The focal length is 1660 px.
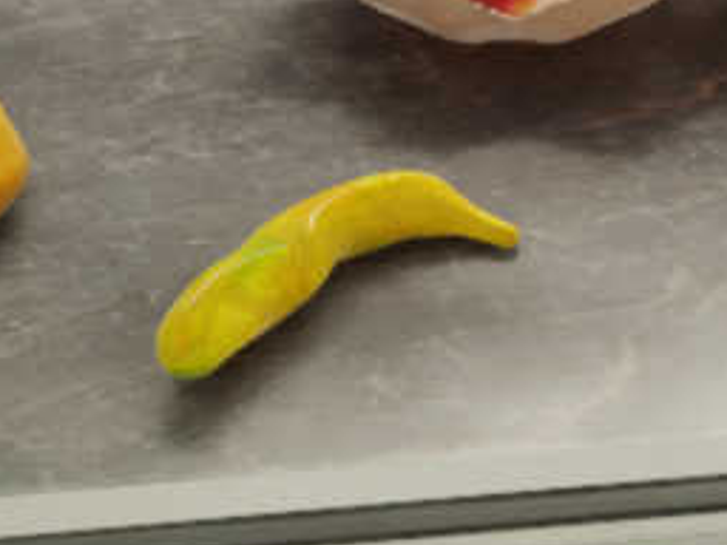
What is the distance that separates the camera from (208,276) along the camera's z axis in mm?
673

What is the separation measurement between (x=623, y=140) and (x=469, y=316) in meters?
0.186

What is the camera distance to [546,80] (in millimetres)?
909

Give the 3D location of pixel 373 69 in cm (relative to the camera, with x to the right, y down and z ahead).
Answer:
(0.6, -11.3, 92.3)

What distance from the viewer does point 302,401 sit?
0.659 m

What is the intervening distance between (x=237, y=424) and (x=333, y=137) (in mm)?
244

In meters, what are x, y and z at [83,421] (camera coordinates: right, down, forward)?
(-0.107, 0.057, 0.651)

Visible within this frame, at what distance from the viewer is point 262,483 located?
0.623m

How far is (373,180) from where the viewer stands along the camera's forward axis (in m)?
0.743

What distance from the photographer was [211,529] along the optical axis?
2.060 feet

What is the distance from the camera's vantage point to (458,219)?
2.477 ft

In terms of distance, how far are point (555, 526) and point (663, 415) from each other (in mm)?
61

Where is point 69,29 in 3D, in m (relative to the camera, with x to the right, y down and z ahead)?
(-0.171, -0.142, 0.975)

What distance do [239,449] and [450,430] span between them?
8.0cm

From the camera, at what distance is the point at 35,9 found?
100.1 centimetres

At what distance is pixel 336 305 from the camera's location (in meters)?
0.718
